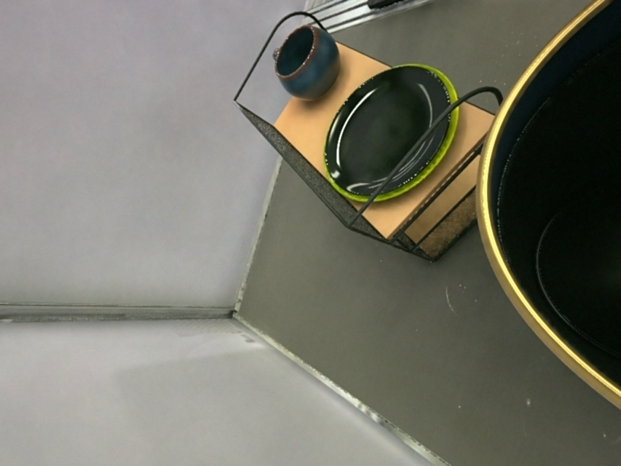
How far off is the wooden rack at <450, 195> from whoever took this picture? roughly 0.450 meters
Which is the more faraway one, the dark blue cup at <311, 52> or the green plate at <403, 189>? the dark blue cup
Depth of the point at <237, 5> from the viewer? roughly 0.649 meters
How far into the scene is the point at <373, 273>, counting from the camera? roughly 0.514 meters
Distance of the point at <329, 160> from the lens? roughly 0.373 meters
Estimate the distance from the camera to the point at <477, 464>. roughly 0.379 meters
